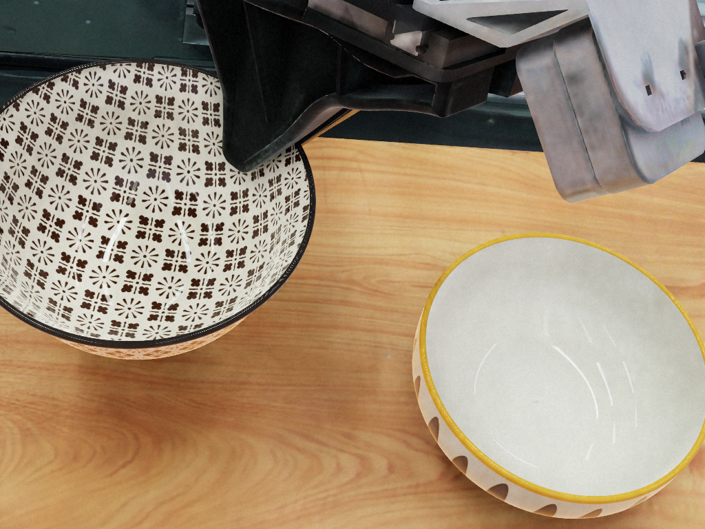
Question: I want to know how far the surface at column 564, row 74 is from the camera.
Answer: around 8.5 inches

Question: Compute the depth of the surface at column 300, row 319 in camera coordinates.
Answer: around 15.5 inches

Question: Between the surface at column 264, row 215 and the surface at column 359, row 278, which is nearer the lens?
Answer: the surface at column 264, row 215

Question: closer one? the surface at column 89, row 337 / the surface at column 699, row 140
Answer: the surface at column 699, row 140

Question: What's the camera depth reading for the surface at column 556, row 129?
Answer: around 8.8 inches

